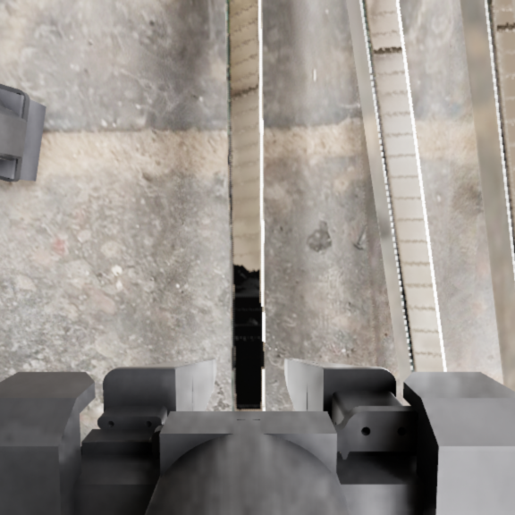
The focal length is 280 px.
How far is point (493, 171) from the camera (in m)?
0.177
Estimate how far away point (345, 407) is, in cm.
10.2
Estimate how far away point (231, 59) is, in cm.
16.6
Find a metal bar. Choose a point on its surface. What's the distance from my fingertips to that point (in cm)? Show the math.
Where the fingertips would meet: pixel (250, 364), depth ≈ 18.3 cm
Metal bar: pixel (249, 239), depth ≈ 17.2 cm
Ahead = object depth - fingertip depth = 17.2 - 18.3 = -1.1 cm
Right of the fingertips ≈ 0.0 cm
Down from the fingertips ≈ -8.0 cm
Total distance = √(ahead² + right² + down²) = √((-1.1)² + 0.0² + (-8.0)²) = 8.1 cm
